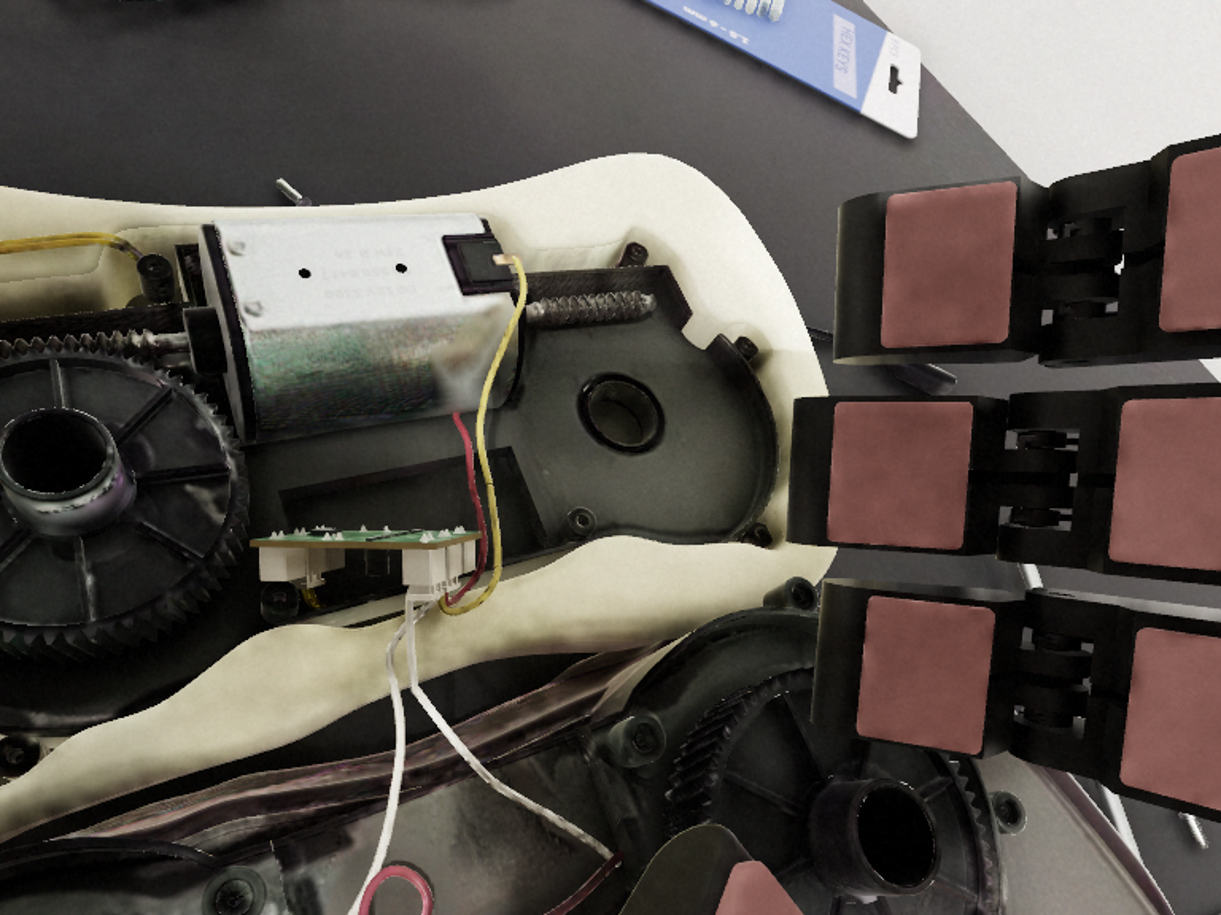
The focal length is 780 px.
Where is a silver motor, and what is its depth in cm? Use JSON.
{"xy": [342, 328], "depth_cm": 17.3}
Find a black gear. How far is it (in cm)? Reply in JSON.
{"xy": [72, 505], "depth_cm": 14.4}
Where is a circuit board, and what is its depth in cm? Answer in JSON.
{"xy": [450, 547], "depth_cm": 16.2}
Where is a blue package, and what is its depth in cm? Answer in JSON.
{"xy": [845, 42], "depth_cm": 45.0}
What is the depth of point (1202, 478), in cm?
10.7
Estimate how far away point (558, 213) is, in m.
0.228
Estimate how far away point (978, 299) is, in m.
0.119
